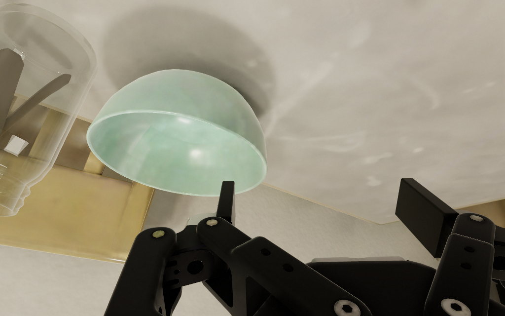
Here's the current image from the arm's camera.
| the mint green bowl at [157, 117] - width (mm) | 120 |
